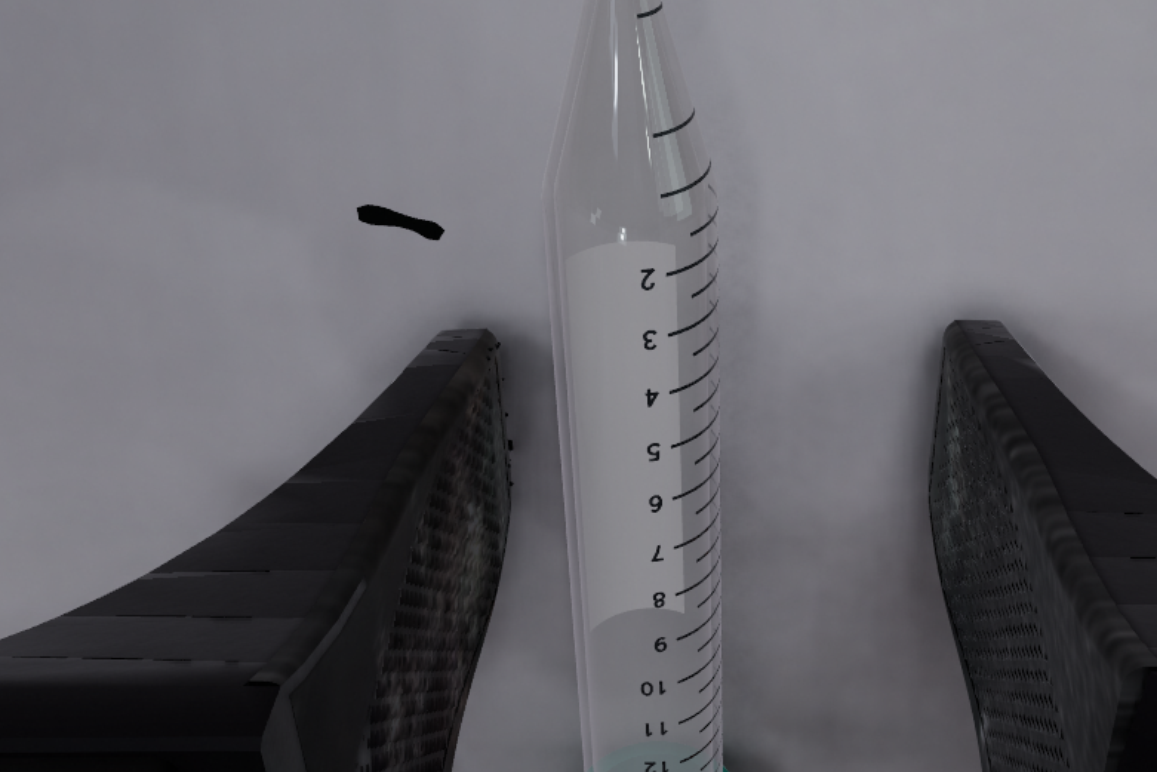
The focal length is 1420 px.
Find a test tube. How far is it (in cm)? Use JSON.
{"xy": [648, 194], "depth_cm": 11.9}
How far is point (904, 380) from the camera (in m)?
0.150
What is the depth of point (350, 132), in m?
0.133
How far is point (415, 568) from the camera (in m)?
0.113
